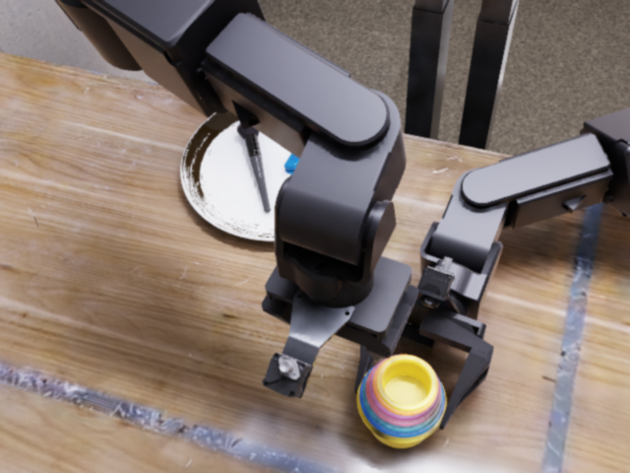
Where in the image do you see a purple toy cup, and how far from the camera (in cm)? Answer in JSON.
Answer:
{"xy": [404, 417], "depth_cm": 62.6}

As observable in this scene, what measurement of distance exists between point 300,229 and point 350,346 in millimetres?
317

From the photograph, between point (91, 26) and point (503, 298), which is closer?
point (91, 26)

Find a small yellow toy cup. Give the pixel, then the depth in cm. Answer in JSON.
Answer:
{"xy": [404, 371], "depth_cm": 66.9}

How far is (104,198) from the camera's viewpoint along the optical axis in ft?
2.947

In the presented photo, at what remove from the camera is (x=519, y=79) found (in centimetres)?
226.6

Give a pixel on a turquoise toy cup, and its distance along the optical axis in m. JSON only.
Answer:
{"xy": [434, 415], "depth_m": 0.637}

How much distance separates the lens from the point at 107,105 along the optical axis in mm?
1005

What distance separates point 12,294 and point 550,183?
61.8 centimetres

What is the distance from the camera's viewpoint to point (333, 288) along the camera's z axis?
1.613 ft

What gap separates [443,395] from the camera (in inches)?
25.75

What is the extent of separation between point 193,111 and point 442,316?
19.91 inches

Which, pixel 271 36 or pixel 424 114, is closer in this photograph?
pixel 271 36

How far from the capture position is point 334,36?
8.045 feet

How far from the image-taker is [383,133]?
17.87 inches

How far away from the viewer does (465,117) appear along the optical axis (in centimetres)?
112.2

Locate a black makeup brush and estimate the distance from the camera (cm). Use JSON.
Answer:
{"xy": [246, 134], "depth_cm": 91.6}

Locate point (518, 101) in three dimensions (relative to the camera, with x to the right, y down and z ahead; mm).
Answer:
(646, -427, 2203)

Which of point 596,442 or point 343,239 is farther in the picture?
point 596,442

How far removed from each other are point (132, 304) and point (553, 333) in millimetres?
471

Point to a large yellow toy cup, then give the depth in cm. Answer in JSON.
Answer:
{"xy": [381, 436], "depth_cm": 64.2}

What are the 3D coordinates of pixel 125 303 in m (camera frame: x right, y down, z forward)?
(-0.219, 0.077, 0.800)
